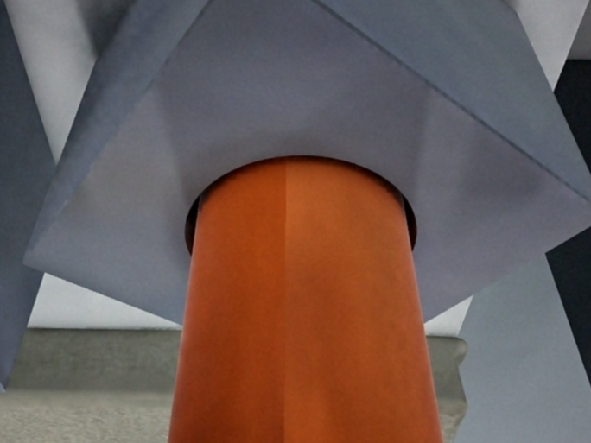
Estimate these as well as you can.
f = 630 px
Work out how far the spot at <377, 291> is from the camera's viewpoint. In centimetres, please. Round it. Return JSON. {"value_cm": 10}
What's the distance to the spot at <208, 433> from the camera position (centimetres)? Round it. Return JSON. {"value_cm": 9}
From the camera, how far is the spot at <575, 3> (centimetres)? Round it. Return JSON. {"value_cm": 18}
